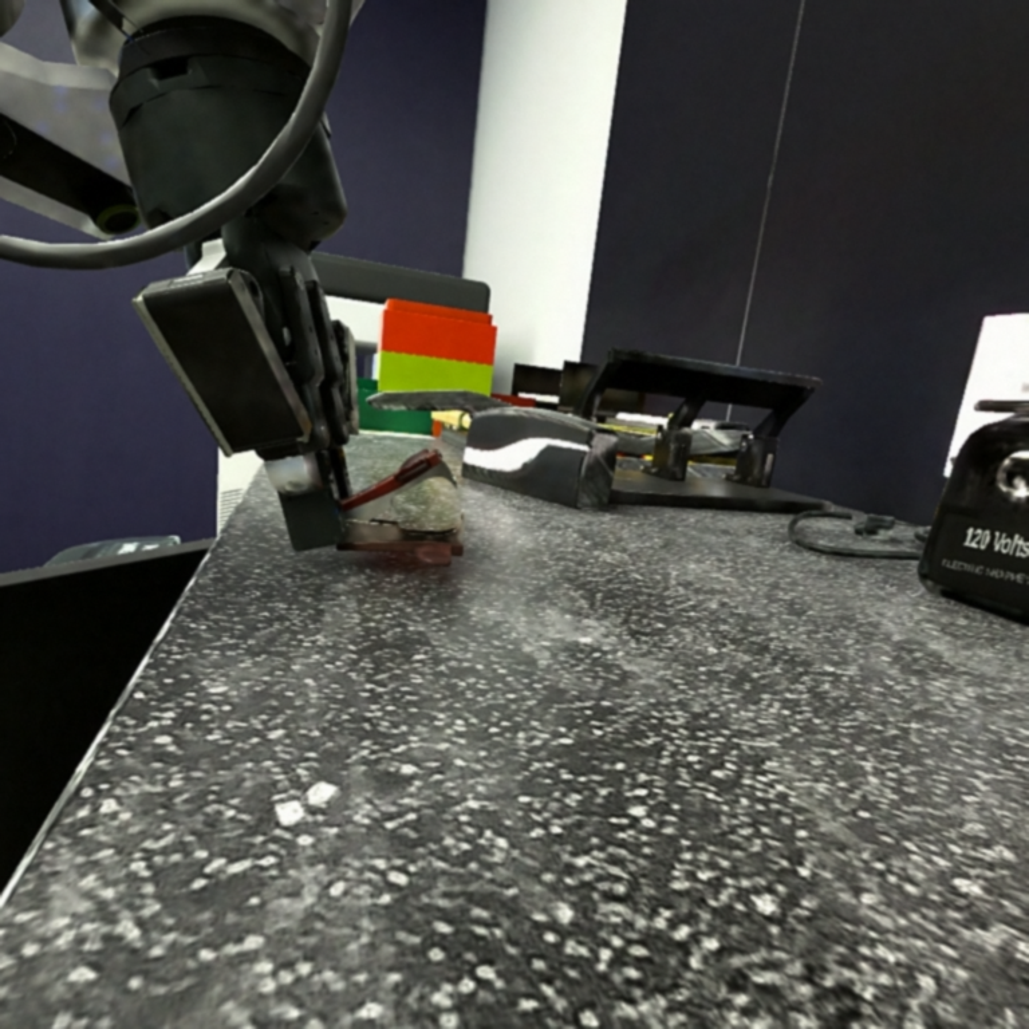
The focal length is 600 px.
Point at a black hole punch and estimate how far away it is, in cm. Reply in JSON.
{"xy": [761, 457], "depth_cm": 64.7}
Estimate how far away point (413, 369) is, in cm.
98.8
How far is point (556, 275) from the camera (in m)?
1.55
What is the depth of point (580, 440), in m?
0.45
